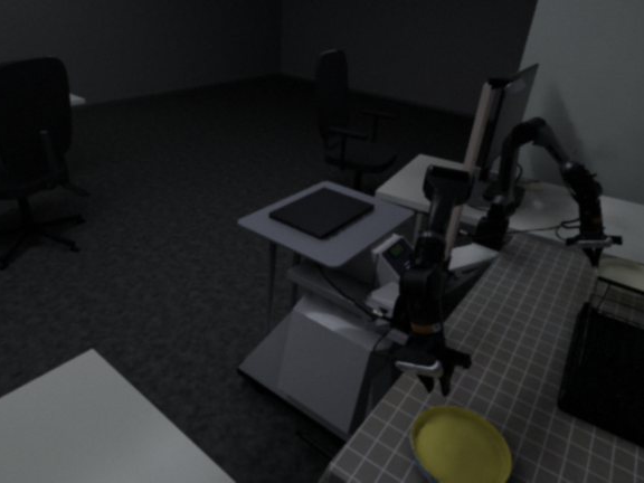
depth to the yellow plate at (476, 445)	0.88 m
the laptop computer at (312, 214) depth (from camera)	1.56 m
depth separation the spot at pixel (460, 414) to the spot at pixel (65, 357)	1.04 m
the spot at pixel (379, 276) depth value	1.46 m
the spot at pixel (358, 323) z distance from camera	1.50 m
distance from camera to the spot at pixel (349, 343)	1.46 m
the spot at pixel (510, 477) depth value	0.85 m
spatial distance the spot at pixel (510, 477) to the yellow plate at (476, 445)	0.07 m
